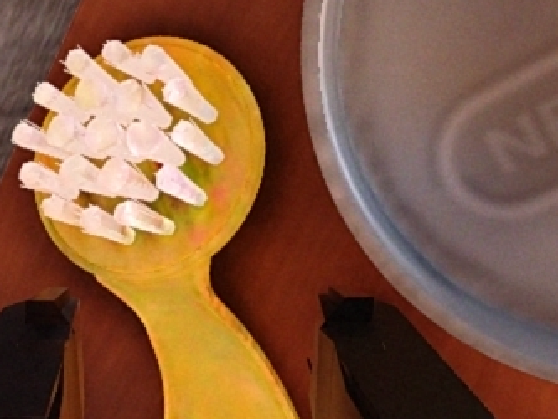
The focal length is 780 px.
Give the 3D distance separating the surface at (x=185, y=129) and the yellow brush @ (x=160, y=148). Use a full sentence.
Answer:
The distance of the surface at (x=185, y=129) from the yellow brush @ (x=160, y=148) is about 0.6 centimeters.
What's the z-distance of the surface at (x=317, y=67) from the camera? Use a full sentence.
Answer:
The z-distance from the camera to the surface at (x=317, y=67) is 7.6 centimeters.
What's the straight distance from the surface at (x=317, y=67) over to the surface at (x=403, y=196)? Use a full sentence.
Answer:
A string stretched from the surface at (x=317, y=67) to the surface at (x=403, y=196) would measure 1.8 centimeters.
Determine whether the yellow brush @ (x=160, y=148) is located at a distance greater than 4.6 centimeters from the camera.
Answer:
yes
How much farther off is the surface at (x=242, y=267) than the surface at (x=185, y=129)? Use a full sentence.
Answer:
With the surface at (x=185, y=129) set to zero depth, the surface at (x=242, y=267) sits at 3.2 centimeters.
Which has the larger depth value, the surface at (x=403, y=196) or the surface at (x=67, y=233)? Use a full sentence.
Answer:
Of the two, the surface at (x=403, y=196) and the surface at (x=67, y=233), the farther is the surface at (x=67, y=233).
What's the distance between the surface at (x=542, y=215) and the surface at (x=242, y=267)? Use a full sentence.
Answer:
A string stretched from the surface at (x=542, y=215) to the surface at (x=242, y=267) would measure 6.8 centimeters.
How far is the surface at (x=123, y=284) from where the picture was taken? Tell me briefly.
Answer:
The scene depth at the surface at (x=123, y=284) is 12.2 centimeters.
